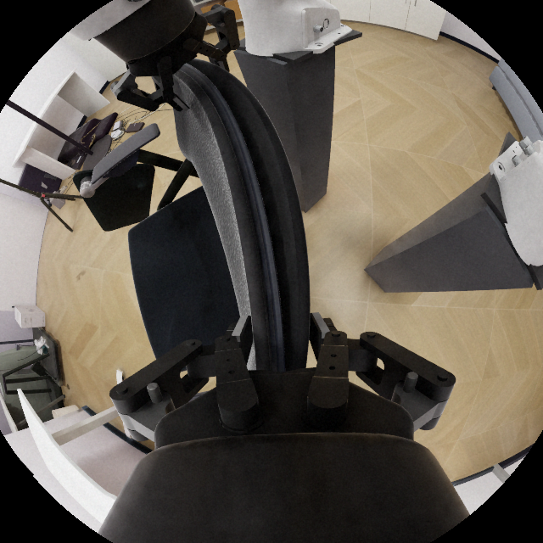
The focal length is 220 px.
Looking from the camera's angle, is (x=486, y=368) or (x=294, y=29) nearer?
(x=294, y=29)

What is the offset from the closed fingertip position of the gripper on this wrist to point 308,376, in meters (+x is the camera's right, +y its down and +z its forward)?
(0.008, 0.000, -0.074)

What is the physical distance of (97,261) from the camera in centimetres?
119.9

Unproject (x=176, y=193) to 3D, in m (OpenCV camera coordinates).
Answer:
(-0.263, -0.217, 0.532)

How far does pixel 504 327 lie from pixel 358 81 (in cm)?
177.6

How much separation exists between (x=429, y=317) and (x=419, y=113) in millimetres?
1228

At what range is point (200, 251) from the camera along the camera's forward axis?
0.50 metres

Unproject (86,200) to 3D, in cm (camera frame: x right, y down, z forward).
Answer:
(-55.3, -21.1, 45.4)

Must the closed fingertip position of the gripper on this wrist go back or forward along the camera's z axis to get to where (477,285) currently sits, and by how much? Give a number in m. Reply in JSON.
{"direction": "forward", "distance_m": 0.115}

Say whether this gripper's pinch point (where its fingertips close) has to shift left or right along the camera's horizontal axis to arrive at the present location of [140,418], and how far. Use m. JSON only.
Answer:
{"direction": "left", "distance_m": 0.054}

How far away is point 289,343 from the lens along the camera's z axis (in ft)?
0.40

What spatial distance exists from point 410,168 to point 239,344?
3.935 ft

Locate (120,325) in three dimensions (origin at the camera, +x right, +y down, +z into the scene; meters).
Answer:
(-0.944, 0.338, 1.102)

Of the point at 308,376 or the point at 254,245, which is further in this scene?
the point at 254,245

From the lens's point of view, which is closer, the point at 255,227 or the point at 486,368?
the point at 255,227

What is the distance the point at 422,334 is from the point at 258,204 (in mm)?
1022

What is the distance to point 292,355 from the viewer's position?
117mm

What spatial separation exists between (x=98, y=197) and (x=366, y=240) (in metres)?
1.03

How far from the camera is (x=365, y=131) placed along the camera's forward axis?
93.3cm

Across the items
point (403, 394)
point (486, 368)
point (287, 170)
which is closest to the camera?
point (403, 394)

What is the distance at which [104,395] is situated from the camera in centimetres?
110.4

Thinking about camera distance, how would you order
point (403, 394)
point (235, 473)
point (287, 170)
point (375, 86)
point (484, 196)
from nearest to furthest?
point (235, 473), point (403, 394), point (287, 170), point (484, 196), point (375, 86)

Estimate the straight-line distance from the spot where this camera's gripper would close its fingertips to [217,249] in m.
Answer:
0.38

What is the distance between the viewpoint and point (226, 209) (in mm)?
248

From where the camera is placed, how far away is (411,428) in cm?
4.3

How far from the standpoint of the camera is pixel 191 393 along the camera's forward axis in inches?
3.64

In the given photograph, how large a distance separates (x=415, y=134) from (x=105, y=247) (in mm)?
2095
